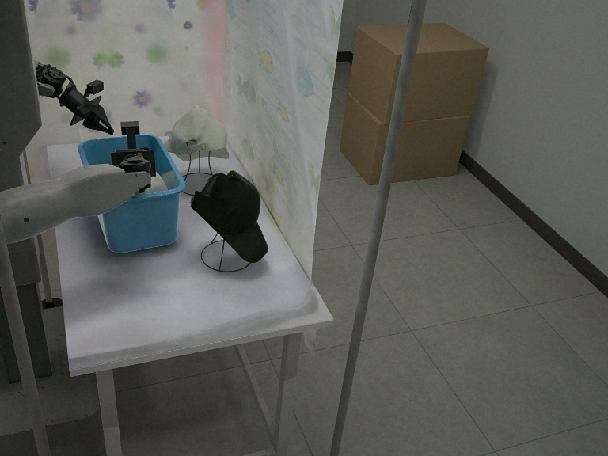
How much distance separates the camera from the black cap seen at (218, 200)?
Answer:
~1.57 metres
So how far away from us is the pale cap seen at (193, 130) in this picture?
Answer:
~1.81 metres
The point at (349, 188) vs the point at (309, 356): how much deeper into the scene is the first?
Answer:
~1.05 metres
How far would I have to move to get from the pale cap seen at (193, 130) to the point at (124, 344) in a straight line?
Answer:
~0.66 metres
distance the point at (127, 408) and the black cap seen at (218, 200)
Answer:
~1.00 metres
